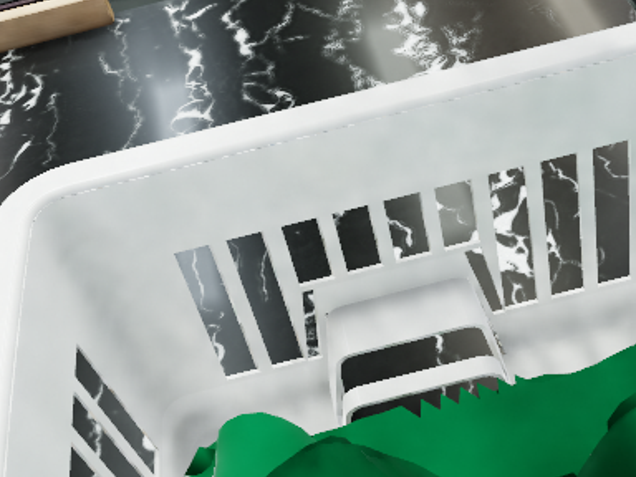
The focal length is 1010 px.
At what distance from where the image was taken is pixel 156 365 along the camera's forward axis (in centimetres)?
41.7

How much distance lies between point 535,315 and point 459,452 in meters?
0.112

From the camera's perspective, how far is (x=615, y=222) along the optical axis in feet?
1.601

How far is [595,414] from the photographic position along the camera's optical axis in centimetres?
34.0

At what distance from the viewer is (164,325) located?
40.3 cm

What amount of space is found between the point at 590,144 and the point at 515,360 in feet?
0.350

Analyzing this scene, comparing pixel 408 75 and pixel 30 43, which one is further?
pixel 30 43

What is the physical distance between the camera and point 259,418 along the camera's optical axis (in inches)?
12.89

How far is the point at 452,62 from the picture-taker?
59.3 cm

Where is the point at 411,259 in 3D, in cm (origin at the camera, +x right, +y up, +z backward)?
(3.7, -0.8, -39.8)

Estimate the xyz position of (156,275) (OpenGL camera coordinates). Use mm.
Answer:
(-61, -14, -385)

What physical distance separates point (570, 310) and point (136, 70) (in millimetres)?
343

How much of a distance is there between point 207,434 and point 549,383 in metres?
0.154

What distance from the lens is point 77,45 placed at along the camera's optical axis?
0.682 metres

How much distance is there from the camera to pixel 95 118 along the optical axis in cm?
62.4
